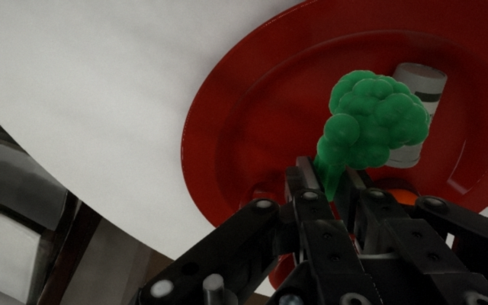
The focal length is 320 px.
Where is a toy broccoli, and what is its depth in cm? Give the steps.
Location: (358, 112)
Opposite edges: (317, 151), (410, 91)
Span in the image = √((410 - 317)² + (151 - 91)²) = 111 px
Actual span ≈ 4.3 cm
Depth = focal length · actual span / span in the image = 320 · 4.3 / 111 = 12.4 cm
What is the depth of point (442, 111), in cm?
23.7
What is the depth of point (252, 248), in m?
0.102
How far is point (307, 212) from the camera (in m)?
0.111
